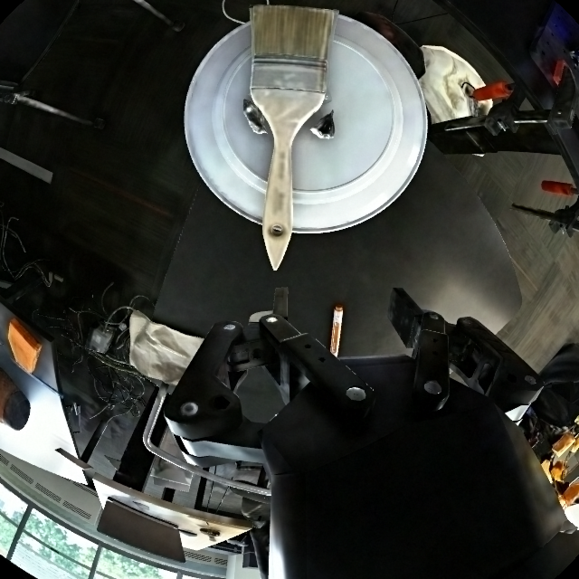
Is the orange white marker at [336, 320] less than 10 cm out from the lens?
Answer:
no
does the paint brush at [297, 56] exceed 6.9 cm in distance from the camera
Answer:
yes
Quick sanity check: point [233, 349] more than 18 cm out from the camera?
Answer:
no
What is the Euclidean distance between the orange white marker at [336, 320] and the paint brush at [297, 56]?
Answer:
27.9 cm
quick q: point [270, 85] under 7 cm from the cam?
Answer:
no
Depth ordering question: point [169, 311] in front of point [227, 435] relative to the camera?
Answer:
no
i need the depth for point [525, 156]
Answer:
80.5 cm
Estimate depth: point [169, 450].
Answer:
108.9 cm
